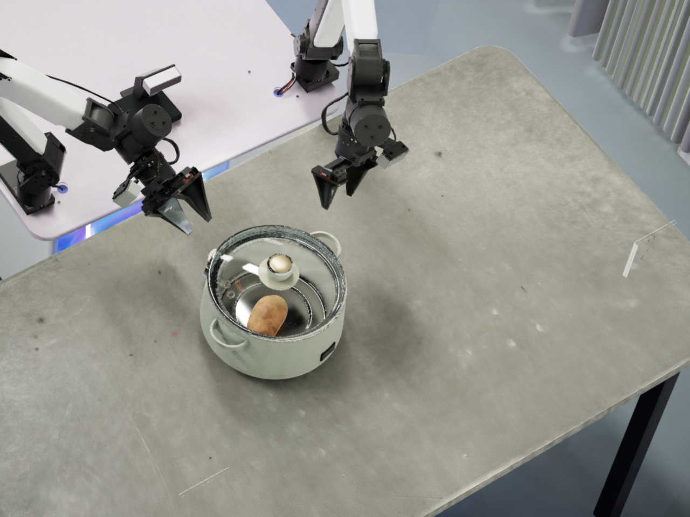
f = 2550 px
Prompt: Work out how far the clear glass lid @ x=285, y=275 is from the camera's viewpoint. (Unit: m) Digits only.
Response: 4.27

Prompt: Measure how far point x=140, y=458 and point x=422, y=246 are from each other. (Unit: m) Digits only.
Response: 0.68

Prompt: Find the depth of the pale green pot @ x=264, y=365. (Unit: m) Digits only.
Response: 4.30

Prompt: What is the distance between the camera and point x=140, y=458, in m? Digits only.
Response: 4.24

Prompt: Where along the depth axis is point x=163, y=402, counting from the camera, in m? Digits only.
Response: 4.31

Prompt: Any idea how far the pale green pot @ x=264, y=365 is from the clear glass lid @ x=285, y=275, in m? Digits only.
Response: 0.16

